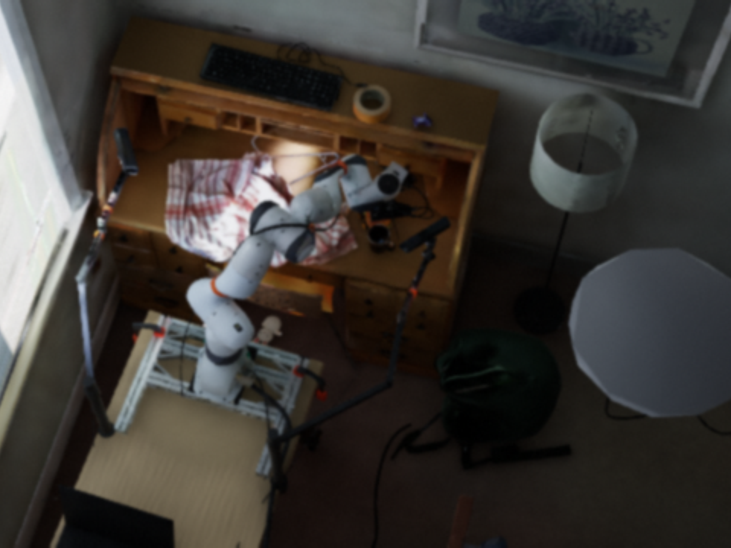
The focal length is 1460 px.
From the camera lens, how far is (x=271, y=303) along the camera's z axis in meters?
5.075

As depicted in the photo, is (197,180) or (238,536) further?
(197,180)

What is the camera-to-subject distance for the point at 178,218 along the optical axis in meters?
4.964

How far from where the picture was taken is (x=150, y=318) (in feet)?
15.839

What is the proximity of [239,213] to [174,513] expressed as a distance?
1065 mm

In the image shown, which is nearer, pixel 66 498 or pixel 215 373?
pixel 66 498

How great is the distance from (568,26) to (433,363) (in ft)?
4.925

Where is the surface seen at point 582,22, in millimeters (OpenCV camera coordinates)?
(641, -745, 4345)

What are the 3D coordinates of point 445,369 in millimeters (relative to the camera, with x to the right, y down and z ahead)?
(280, 334, 5143)

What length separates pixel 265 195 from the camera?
16.365 ft

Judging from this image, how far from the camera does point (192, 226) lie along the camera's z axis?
16.274 ft

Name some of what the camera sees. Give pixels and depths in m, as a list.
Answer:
- bag (489, 367): 5.106 m
- wooden furniture (169, 264): 5.197 m
- black keyboard (314, 86): 4.712 m

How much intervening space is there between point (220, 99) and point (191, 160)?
37.5 cm

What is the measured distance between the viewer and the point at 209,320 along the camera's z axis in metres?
4.383

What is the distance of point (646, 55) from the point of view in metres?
4.415

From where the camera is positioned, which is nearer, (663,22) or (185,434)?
(663,22)

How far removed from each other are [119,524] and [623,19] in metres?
2.105

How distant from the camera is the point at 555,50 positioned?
14.791 ft
